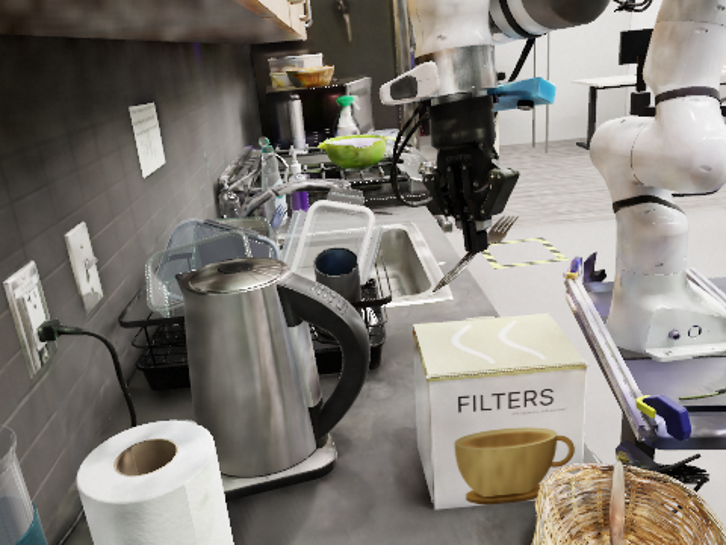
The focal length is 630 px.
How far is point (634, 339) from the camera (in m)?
1.078
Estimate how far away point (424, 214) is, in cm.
176.0
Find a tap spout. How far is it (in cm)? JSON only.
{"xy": [256, 199], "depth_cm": 136.1}
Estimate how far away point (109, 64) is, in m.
1.036
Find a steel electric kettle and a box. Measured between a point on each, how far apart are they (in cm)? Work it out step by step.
Steel electric kettle: pixel (276, 433), depth ≈ 69.5 cm
Box: pixel (501, 415), depth ≈ 62.0 cm
Gap across the image ≈ 23.5 cm
Depth gap = 69.5 − 62.0 = 7.5 cm
Straight-line distance = √(gap across the image² + depth gap²) = √(23.5² + 7.5²) = 24.7 cm
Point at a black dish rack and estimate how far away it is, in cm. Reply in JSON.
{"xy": [159, 376], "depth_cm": 92.6}
